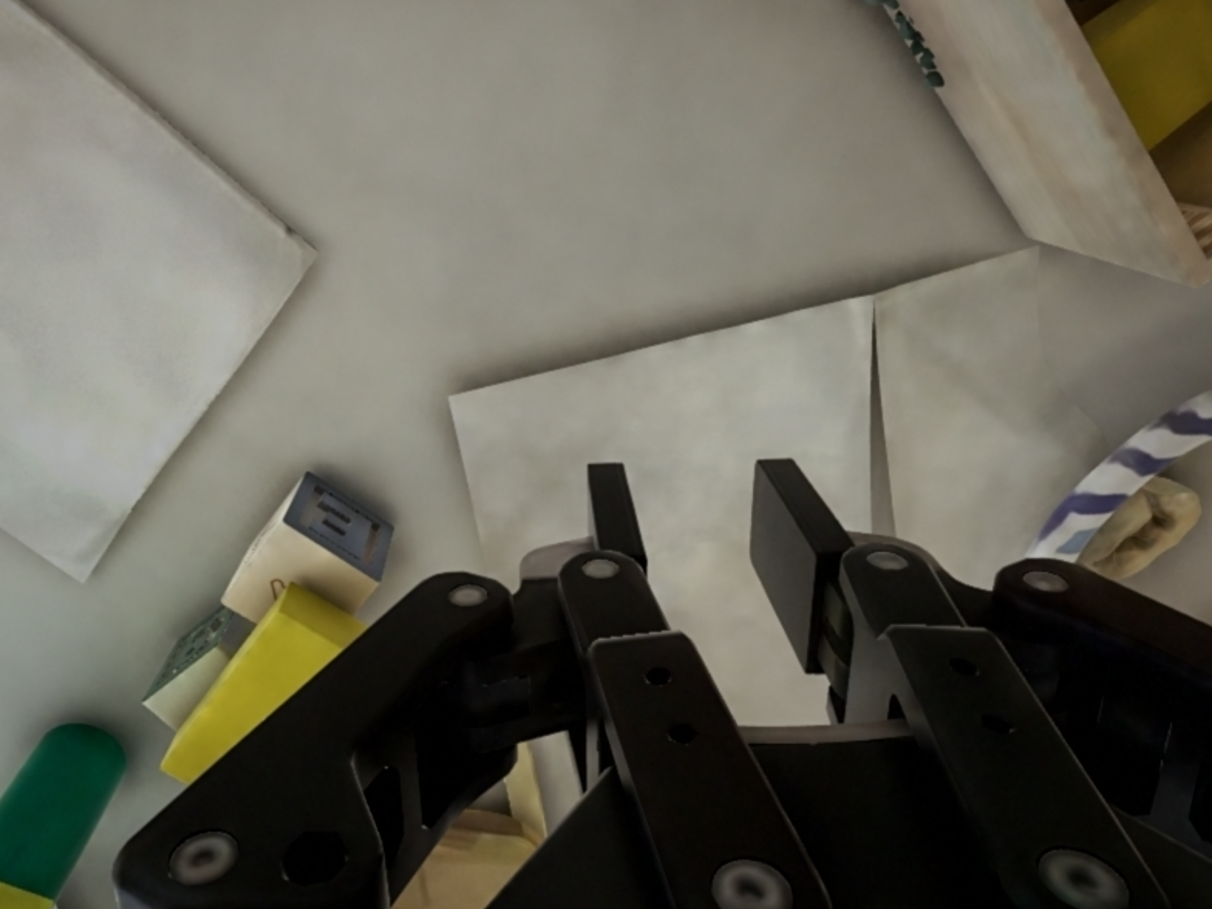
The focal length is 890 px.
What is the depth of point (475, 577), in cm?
12.3
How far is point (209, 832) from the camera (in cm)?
8.2
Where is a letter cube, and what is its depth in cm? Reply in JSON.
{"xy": [319, 523], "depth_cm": 23.6}
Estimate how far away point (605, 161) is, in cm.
22.6
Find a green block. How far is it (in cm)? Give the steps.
Position in the image: (62, 798)
Endpoints: (7, 785), (92, 836)
Apparent span = √((92 − 7)² + (836 − 785)²) = 99 px
Real span ≈ 2.8 cm
Distance = focal length × real span / apparent span = 890 × 2.8 / 99 = 25.2 cm
